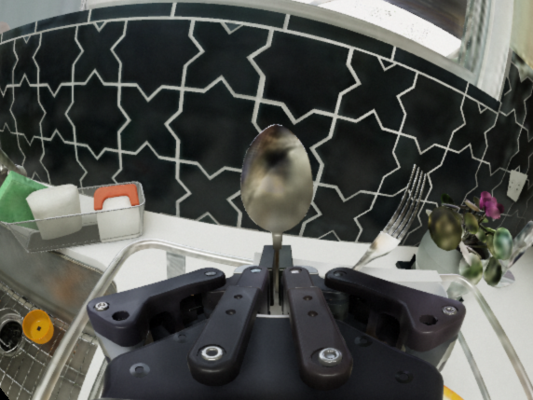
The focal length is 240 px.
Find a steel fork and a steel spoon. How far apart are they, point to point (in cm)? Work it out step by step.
Steel fork: at (386, 245), depth ≈ 14.5 cm
Steel spoon: at (287, 202), depth ≈ 13.4 cm
Gap across the image ≈ 7.2 cm
Depth gap = 14.5 - 13.4 = 1.1 cm
Straight-line distance = √(gap across the image² + depth gap²) = √(7.2² + 1.1²) = 7.3 cm
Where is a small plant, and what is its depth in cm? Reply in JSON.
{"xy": [463, 260], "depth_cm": 24.0}
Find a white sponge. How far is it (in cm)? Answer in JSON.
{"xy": [63, 202], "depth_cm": 21.5}
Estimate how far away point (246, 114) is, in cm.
31.6
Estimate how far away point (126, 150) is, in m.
0.327
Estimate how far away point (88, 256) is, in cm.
25.1
